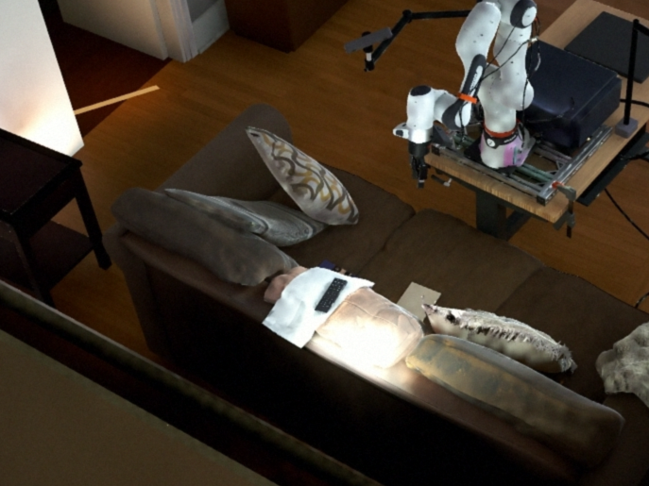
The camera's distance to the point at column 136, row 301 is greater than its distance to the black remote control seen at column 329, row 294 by 0.71 m.
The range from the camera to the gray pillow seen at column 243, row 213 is 4.47 m.
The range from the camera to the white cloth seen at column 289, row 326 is 4.11 m.
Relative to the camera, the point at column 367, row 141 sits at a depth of 5.90 m.
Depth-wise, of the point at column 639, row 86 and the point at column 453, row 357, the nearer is the point at column 453, row 357.
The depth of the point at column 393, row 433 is 4.21 m.
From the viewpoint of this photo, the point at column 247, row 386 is 4.71 m away.
